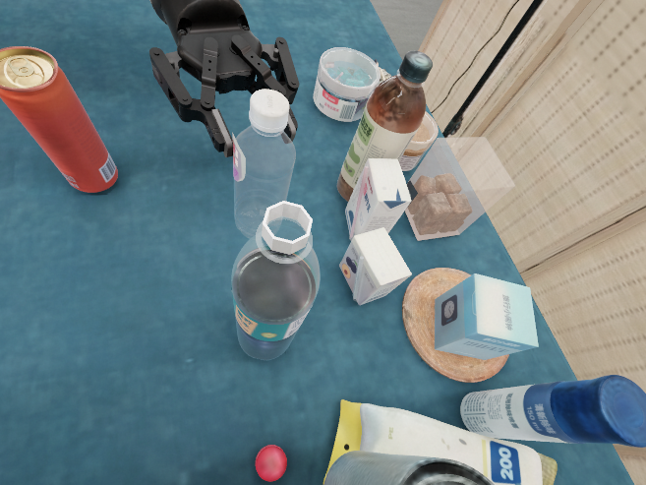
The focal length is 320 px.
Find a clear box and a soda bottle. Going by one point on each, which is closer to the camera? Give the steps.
Clear box: at (430, 193), depth ~ 42.1 cm
Soda bottle: at (278, 297), depth ~ 18.6 cm
Comparison: 18.6 < 42.1
Closer to the camera: soda bottle
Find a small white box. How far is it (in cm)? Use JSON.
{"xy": [377, 273], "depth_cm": 33.3}
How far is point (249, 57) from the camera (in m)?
0.30
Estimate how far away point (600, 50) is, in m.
0.74
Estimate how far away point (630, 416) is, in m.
0.23
